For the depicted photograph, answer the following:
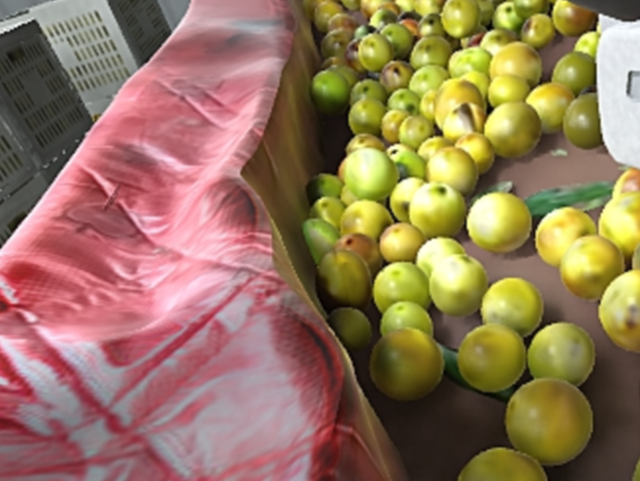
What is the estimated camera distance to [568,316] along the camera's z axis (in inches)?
15.15

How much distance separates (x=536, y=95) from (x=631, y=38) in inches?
8.35

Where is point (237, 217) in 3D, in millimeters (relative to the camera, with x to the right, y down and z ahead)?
(-39, -9, 406)

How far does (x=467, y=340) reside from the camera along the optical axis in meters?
0.354

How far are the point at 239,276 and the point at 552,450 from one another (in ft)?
0.522

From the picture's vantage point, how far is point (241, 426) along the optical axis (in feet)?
0.914

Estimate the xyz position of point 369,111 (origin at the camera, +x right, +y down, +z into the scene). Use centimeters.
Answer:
(4.8, -10.6, 65.3)

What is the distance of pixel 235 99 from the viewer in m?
0.606

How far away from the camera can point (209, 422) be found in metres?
0.287

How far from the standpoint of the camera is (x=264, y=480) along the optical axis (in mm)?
251

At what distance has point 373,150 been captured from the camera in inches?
20.11

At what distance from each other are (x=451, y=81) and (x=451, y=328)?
0.826 ft

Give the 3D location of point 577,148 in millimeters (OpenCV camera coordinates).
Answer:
(191, -67, 528)

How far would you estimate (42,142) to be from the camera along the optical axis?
205.7 cm

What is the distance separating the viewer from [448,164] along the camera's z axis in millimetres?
510
